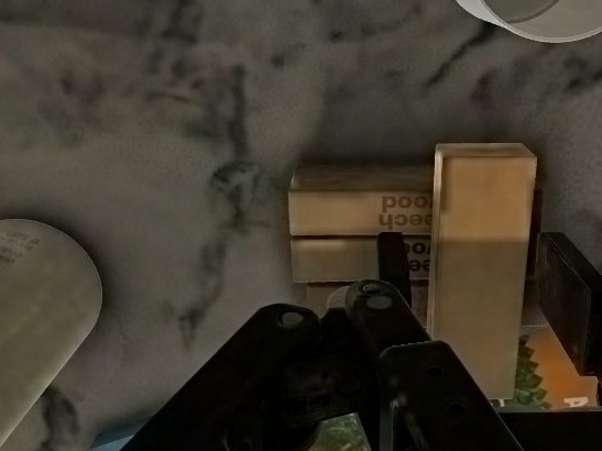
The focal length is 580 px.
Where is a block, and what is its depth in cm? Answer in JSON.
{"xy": [497, 180], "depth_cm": 15.4}
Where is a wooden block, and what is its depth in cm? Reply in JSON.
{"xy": [330, 194], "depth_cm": 17.0}
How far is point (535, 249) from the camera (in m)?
0.18
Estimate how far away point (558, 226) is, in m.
0.20
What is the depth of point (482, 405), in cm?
8.4
